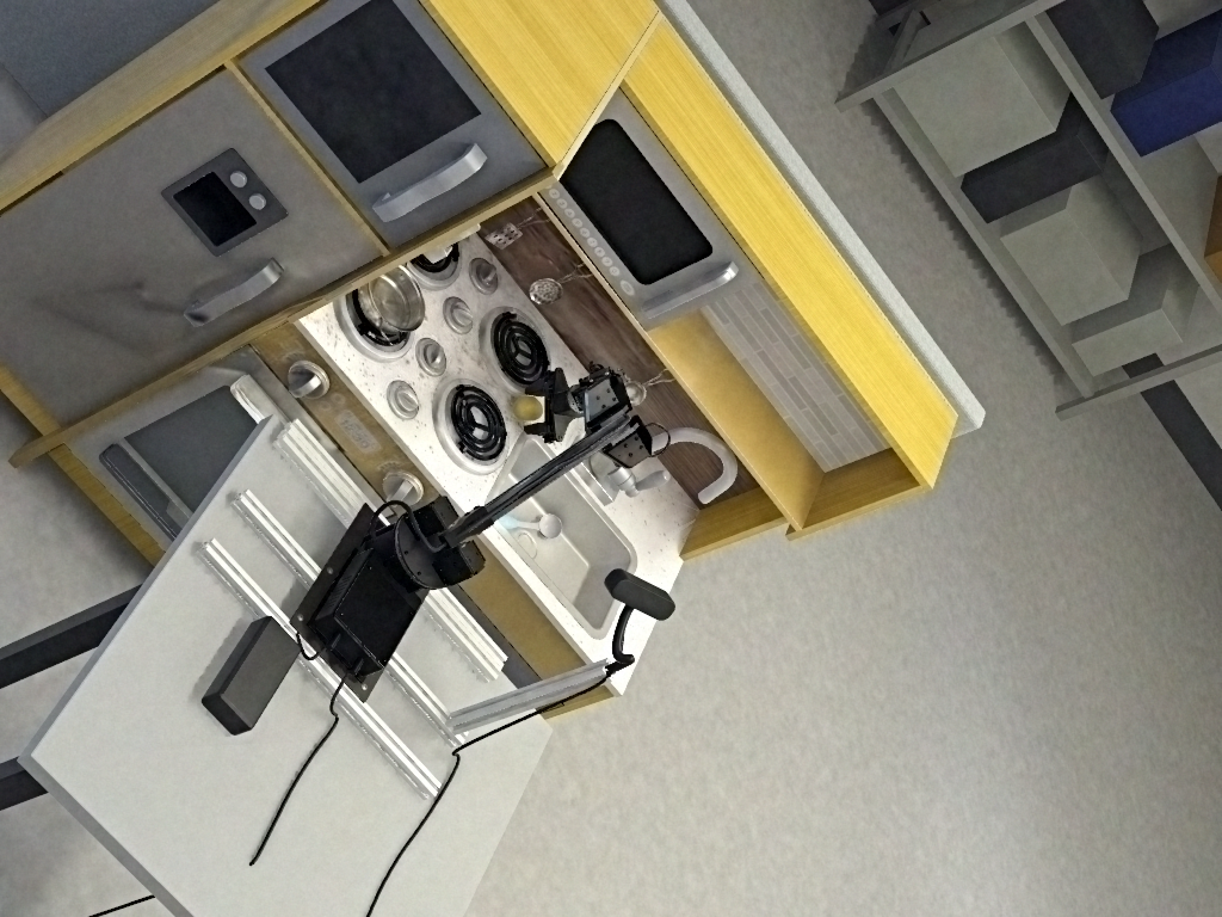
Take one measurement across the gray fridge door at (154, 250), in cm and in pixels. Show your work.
Real span ≈ 28.9 cm
Opposite edges: (92, 155), (215, 343)
Span in the image = √((215 − 92)² + (343 − 155)²) = 225 px
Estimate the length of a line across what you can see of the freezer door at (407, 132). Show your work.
Real span ≈ 28.5 cm
Opposite edges: (312, 11), (467, 208)
Span in the image = √((467 − 312)² + (208 − 11)²) = 251 px
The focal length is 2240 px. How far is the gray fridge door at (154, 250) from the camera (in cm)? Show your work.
Distance from the camera = focal length × real span ÷ span in the image = 2240 × 28.9 ÷ 225 = 287.7 cm
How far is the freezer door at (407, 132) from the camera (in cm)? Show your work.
Distance from the camera = focal length × real span ÷ span in the image = 2240 × 28.5 ÷ 251 = 254.3 cm
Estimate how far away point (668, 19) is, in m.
2.892
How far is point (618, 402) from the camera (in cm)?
263.8
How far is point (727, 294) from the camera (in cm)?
283.6
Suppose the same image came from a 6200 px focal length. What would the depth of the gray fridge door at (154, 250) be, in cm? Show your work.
Distance from the camera = focal length × real span ÷ span in the image = 6200 × 28.9 ÷ 225 = 796.4 cm
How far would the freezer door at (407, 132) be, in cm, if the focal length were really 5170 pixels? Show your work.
Distance from the camera = focal length × real span ÷ span in the image = 5170 × 28.5 ÷ 251 = 587.0 cm
